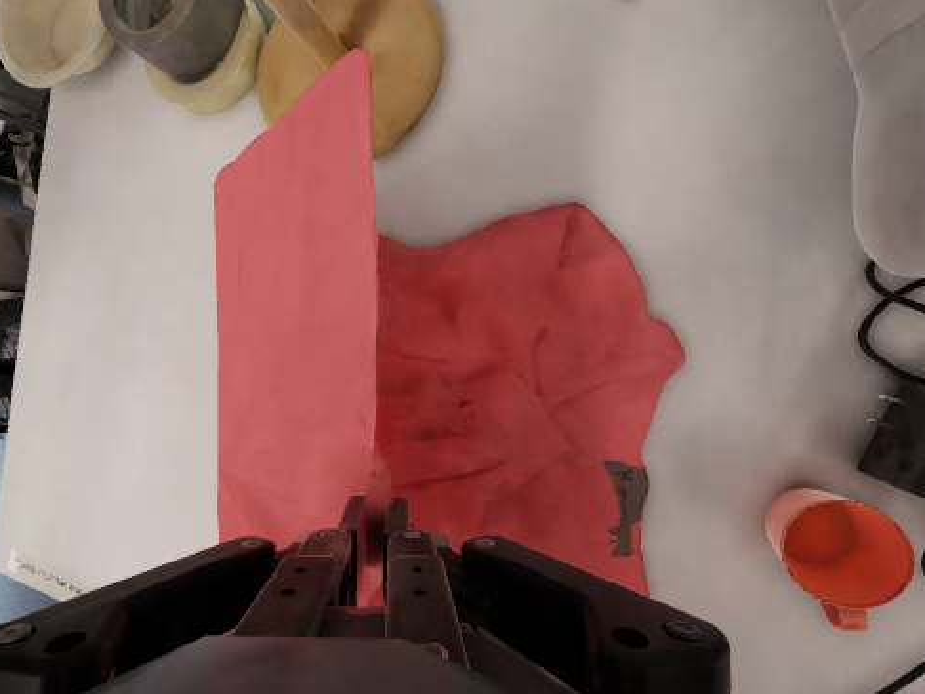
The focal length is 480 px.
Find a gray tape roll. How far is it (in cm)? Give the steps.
Pixel: (191, 35)
Edges: (104, 25), (240, 25)
Size in the image = 240 - 104 = 136 px
Actual size ≈ 10.6 cm
Distance = focal length × actual size / size in the image = 480 × 10.6 / 136 = 37.4 cm
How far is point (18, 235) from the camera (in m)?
1.10
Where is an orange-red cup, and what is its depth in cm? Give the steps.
Pixel: (845, 561)
Edges: (799, 585), (876, 509)
Size in the image = √((876 - 799)² + (585 - 509)²) = 108 px
Actual size ≈ 5.8 cm
Distance = focal length × actual size / size in the image = 480 × 5.8 / 108 = 25.8 cm
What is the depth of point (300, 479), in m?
0.20
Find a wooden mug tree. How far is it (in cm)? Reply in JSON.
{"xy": [378, 23], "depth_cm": 37.7}
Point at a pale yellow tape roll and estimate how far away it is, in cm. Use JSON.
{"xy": [218, 96], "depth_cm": 41.6}
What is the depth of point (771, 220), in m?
0.30
